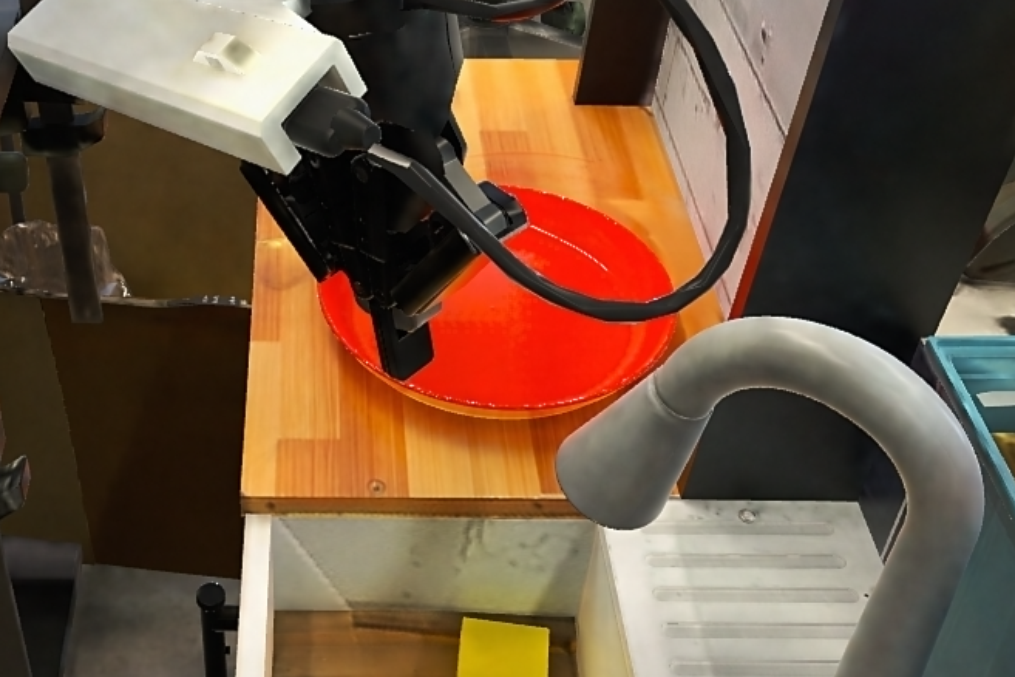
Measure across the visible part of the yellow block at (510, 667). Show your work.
Actual size ≈ 4.1 cm
Edges: (457, 660), (548, 672)
Size in the image = √((548 − 457)² + (672 − 660)²) = 92 px
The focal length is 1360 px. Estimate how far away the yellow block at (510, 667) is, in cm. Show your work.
Distance = focal length × actual size ÷ size in the image = 1360 × 4.1 ÷ 92 = 60.6 cm
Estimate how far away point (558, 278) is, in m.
0.730
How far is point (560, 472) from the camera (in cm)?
44.6
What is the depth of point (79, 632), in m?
1.253
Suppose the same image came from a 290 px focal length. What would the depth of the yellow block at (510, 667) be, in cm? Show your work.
Distance = focal length × actual size ÷ size in the image = 290 × 4.1 ÷ 92 = 12.9 cm
